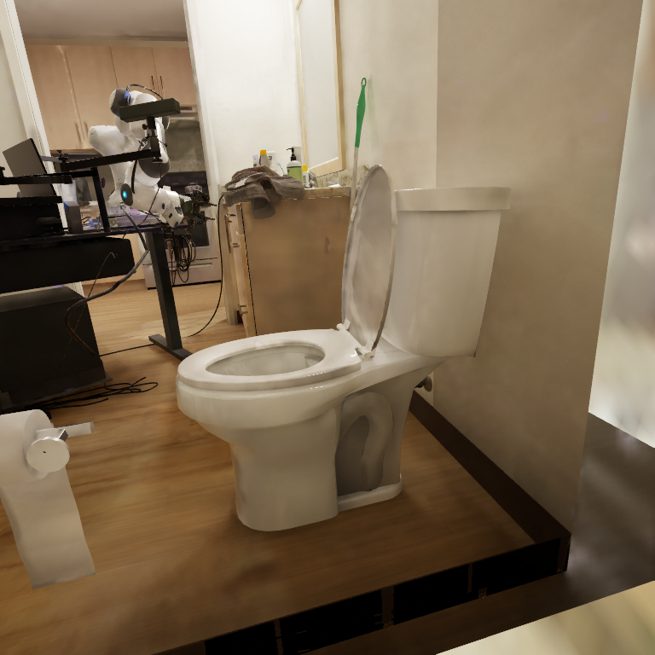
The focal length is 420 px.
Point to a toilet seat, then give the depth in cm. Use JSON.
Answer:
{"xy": [344, 362], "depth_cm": 97.0}

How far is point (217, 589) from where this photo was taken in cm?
90.5

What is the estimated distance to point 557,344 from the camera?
2.745ft

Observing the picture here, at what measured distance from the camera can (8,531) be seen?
111.3 cm

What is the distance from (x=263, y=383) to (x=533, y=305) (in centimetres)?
59.6

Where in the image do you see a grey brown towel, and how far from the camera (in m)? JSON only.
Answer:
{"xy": [266, 185], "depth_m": 1.792}

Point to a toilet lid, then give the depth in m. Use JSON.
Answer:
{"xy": [361, 263], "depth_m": 1.106}

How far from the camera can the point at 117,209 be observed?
1.911 metres

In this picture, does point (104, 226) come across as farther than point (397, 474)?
Yes

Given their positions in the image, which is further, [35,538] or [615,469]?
[615,469]

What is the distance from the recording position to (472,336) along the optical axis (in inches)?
38.08

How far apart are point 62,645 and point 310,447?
602 mm

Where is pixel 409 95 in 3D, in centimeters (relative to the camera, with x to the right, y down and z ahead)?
(25.1, -71.0, 128.3)

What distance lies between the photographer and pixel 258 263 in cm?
169.0

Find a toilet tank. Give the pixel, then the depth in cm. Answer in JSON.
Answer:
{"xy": [494, 201], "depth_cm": 82.4}

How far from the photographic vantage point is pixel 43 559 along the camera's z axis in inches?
28.04

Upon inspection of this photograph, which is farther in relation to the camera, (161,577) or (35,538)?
(161,577)

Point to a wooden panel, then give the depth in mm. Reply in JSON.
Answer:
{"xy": [247, 292], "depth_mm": 1709}

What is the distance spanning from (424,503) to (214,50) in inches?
103.54

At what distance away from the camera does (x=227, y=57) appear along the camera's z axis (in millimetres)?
2470

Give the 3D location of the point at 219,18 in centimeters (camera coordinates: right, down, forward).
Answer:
(-61.8, -177.2, 240.9)

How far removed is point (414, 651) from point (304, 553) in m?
0.312
